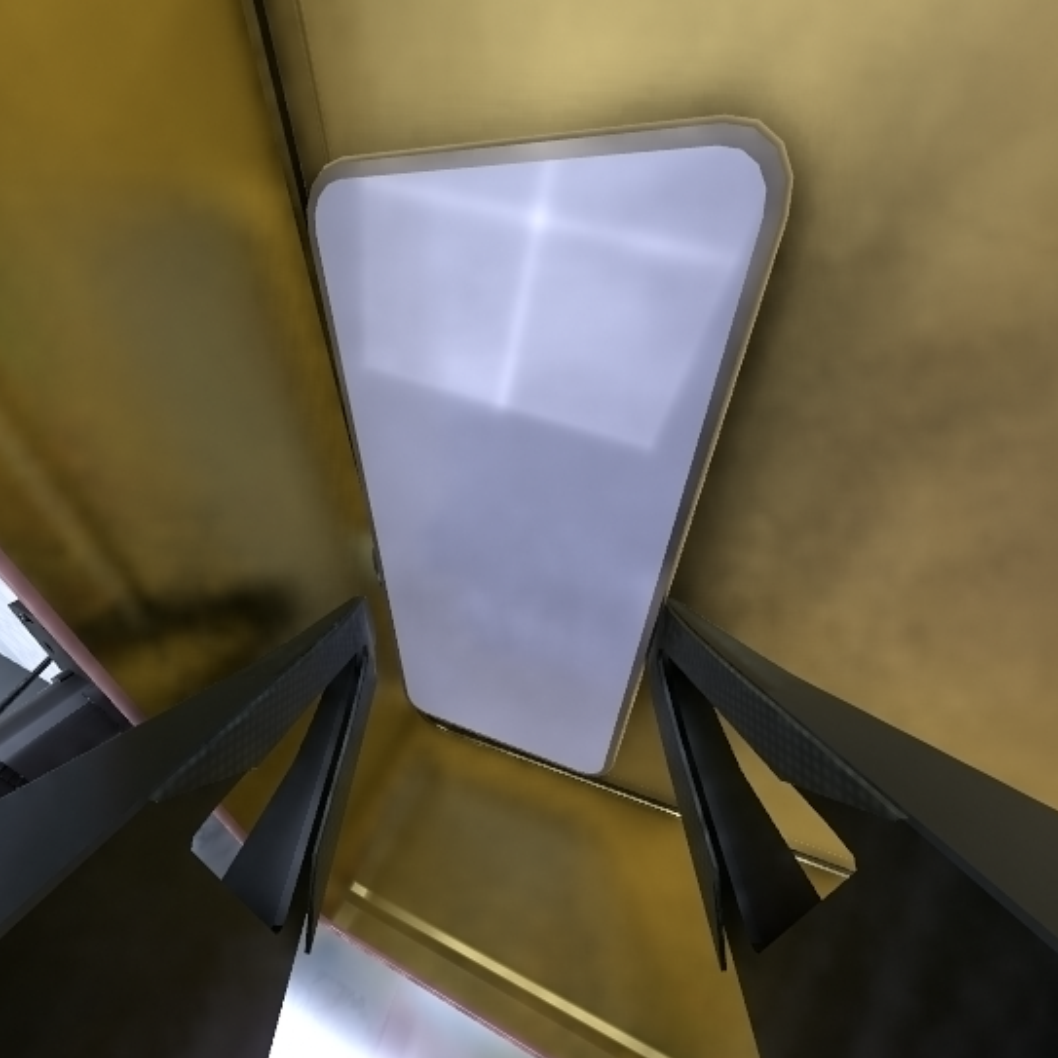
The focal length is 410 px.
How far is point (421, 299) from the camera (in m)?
0.072
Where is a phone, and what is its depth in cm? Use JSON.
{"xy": [640, 283], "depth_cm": 5.9}
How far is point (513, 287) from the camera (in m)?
0.065
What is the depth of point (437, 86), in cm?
6.3
